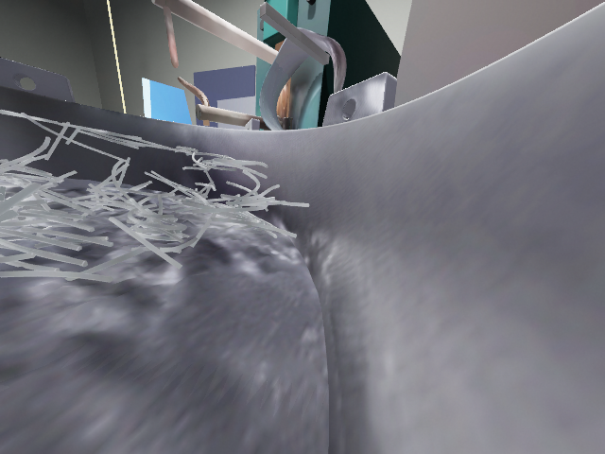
**Please give distance of the spot at pixel (169,19) from the spot at pixel (85,396). Measure in cm. Answer in a sentence.**
As the crow flies, the spot at pixel (169,19) to the spot at pixel (85,396) is 71 centimeters.

**Which is at less depth: the spot at pixel (57,276) or the spot at pixel (381,138)? Answer in a sentence.**
In this photo, of the spot at pixel (57,276) and the spot at pixel (381,138), the one closer to the camera is the spot at pixel (57,276).

**Please tell me the depth of the spot at pixel (166,309) as seen from the camera. Measure in cm. Answer in a sentence.**
The camera's distance to the spot at pixel (166,309) comes out to 6 centimeters.

**How far is the spot at pixel (305,64) from me, looking through this camera (cm)? Answer in a sentence.**
The estimated depth of the spot at pixel (305,64) from the camera is 64 centimeters.

**When you look at this photo, can you tell me which of the two, the spot at pixel (85,396) or the spot at pixel (169,19), is positioned farther away from the camera that took it? Answer in a sentence.**
Measured from the camera, the farther of the spot at pixel (85,396) and the spot at pixel (169,19) is the spot at pixel (169,19).

